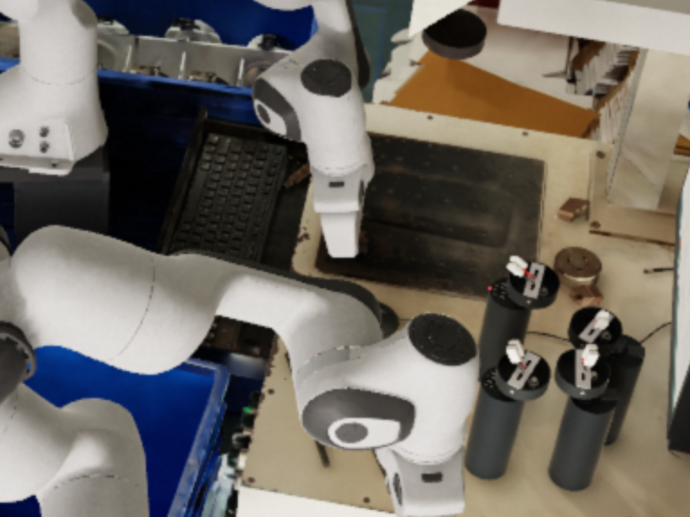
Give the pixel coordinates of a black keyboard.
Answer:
(218, 218)

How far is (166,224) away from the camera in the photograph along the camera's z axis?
9.230ft

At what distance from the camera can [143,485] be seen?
196.1cm

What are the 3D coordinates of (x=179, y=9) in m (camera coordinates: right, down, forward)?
(-0.300, -0.450, 3.441)

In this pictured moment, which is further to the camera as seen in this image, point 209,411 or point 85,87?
point 85,87

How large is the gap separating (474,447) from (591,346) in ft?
0.72

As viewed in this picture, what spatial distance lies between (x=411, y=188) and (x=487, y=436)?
1.795 ft

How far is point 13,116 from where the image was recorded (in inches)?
108.06

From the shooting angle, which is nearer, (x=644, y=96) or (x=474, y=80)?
(x=644, y=96)

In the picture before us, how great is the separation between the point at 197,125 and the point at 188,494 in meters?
0.73

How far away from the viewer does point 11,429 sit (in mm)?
1804

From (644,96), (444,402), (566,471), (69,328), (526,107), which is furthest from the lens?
(526,107)

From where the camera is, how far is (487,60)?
158.28 inches

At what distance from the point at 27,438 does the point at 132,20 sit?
175.6 centimetres

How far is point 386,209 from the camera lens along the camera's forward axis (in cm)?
282.0

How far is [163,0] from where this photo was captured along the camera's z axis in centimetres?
342.9

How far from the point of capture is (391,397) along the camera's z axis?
6.029ft

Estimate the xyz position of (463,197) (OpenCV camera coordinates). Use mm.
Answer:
(178, -92, 2856)

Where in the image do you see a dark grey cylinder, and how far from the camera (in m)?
(501,422), 2.406 m
